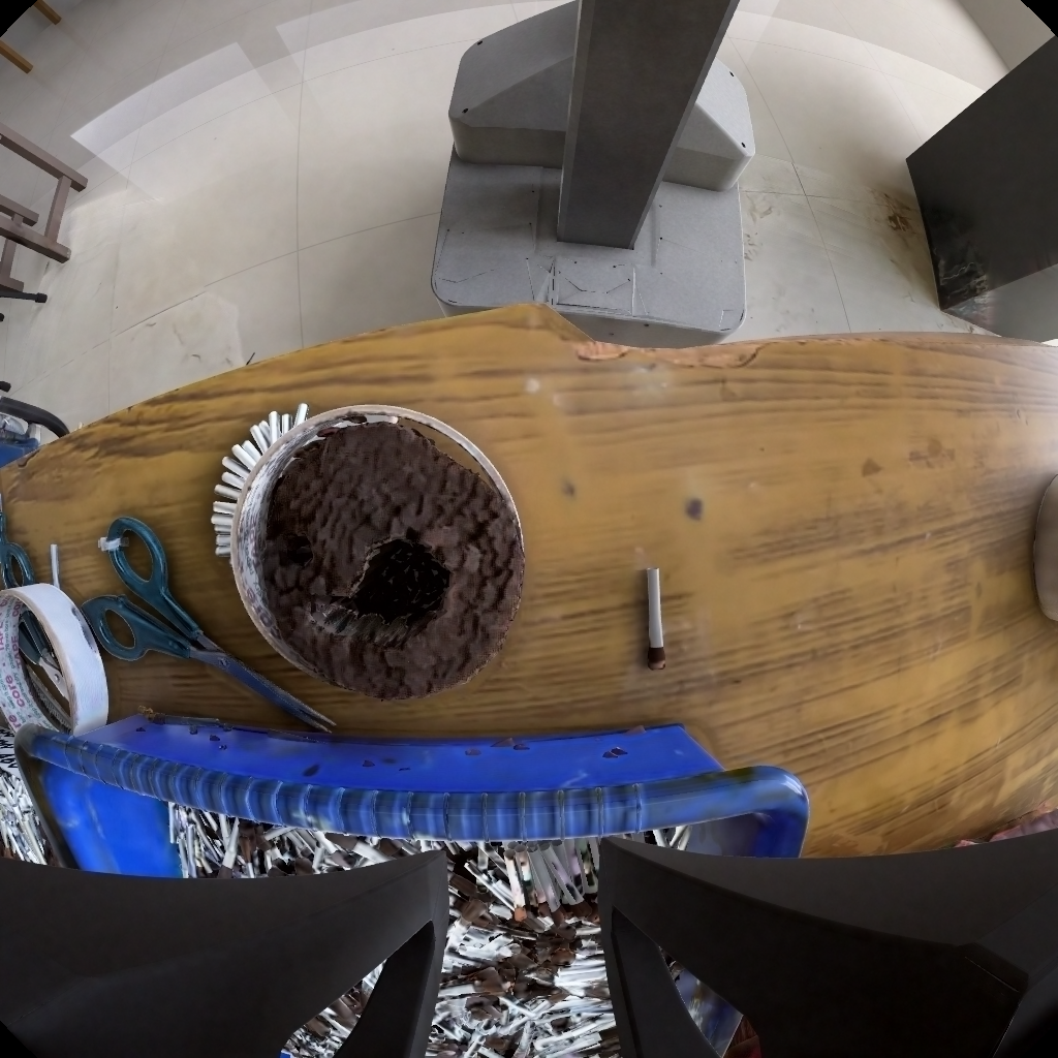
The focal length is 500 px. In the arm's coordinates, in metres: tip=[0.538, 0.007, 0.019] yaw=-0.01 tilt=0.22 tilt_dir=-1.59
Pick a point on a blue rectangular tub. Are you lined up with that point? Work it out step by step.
Blue rectangular tub: at (742, 808)
Spot straight below the gripper: (526, 683)
Offset right in the picture ≈ 0.051 m
Offset up in the picture ≈ -0.005 m
Picture right, in the arm's axes = (cos(yaw), sin(yaw)) = (cos(-0.01), sin(-0.01)) = (1.000, -0.010)
Picture up, in the arm's axes = (-sin(yaw), cos(yaw)) = (0.010, 1.000)
Move = offset right · picture right + offset up · picture up = 0.051 · (1.000, -0.010) + (-0.005) · (0.010, 1.000) = (0.051, -0.006) m
New position = tip + move = (0.538, 0.007) + (0.051, -0.006) = (0.589, 0.001) m
Distance to move = √(0.051² + (-0.006)²) = 0.051 m
Lined up (within 0.02 m)? 0.051 ≥ 0.02, so no
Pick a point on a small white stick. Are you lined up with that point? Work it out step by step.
Small white stick: at (657, 649)
Spot straight below the gripper: (526, 683)
Offset right in the picture ≈ 0.045 m
Offset up in the picture ≈ 0.013 m
Picture right, in the arm's axes = (cos(yaw), sin(yaw)) = (cos(-0.01), sin(-0.01)) = (1.000, -0.010)
Picture up, in the arm's axes = (-sin(yaw), cos(yaw)) = (0.010, 1.000)
Move = offset right · picture right + offset up · picture up = 0.045 · (1.000, -0.010) + 0.013 · (0.010, 1.000) = (0.045, 0.013) m
New position = tip + move = (0.538, 0.007) + (0.045, 0.013) = (0.583, 0.020) m
Distance to move = √(0.045² + 0.013²) = 0.047 m
Lined up (within 0.02 m)? 0.047 ≥ 0.02, so no
